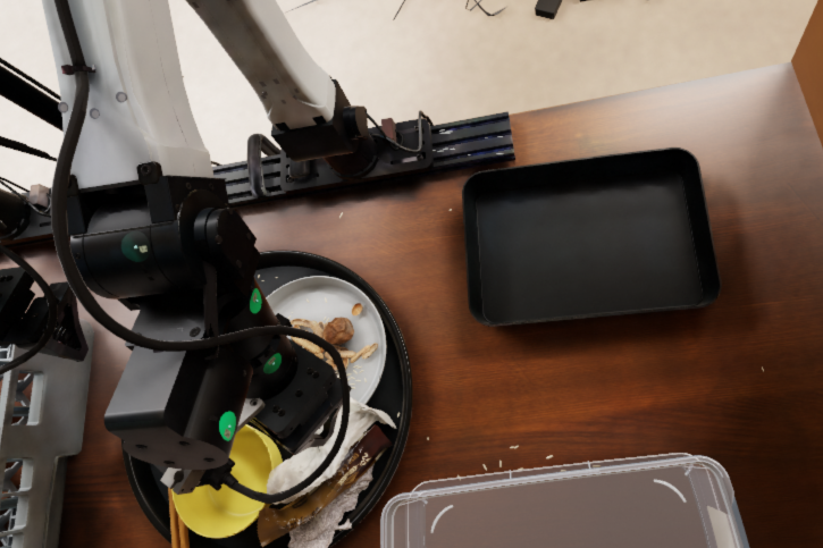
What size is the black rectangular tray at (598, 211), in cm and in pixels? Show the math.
Real size: about 27.5 cm
Edge pixels: (465, 247), (710, 225)
Size in pixels = sqrt((710 - 465)^2 + (247 - 225)^2) = 246 px
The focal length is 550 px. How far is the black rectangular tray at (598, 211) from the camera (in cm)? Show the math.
Depth = focal length * real size / size in pixels = 550 * 27.5 / 246 = 61.5 cm
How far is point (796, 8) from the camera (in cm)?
149.4
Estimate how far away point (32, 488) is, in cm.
61.8
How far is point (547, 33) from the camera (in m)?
1.598
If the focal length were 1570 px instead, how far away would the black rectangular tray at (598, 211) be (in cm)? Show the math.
Depth = focal length * real size / size in pixels = 1570 * 27.5 / 246 = 175.5 cm
